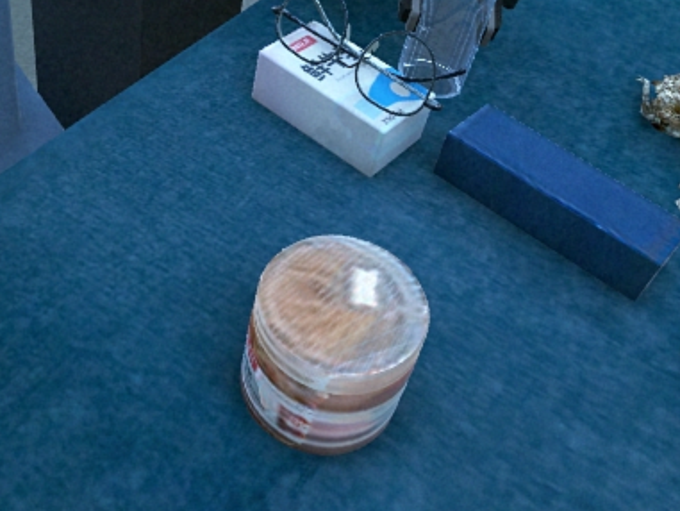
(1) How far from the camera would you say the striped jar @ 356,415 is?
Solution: 0.361 metres
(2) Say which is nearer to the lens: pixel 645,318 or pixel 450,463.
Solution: pixel 450,463
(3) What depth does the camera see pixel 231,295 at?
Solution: 0.438 metres
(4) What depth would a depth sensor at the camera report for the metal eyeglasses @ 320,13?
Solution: 0.519 metres
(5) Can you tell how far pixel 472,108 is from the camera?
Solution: 0.604 metres
